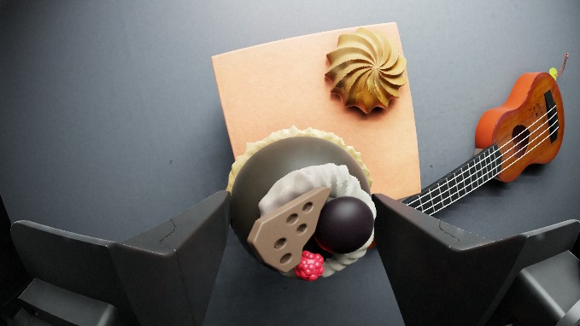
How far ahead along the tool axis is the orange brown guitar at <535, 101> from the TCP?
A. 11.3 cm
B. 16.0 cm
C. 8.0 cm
A

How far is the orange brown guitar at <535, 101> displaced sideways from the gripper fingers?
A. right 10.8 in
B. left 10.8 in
A

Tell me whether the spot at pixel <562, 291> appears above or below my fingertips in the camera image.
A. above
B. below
B

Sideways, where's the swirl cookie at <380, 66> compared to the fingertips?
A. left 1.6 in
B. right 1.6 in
B

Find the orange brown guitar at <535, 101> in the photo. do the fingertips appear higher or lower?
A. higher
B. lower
B

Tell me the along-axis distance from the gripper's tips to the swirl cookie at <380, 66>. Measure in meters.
0.027 m

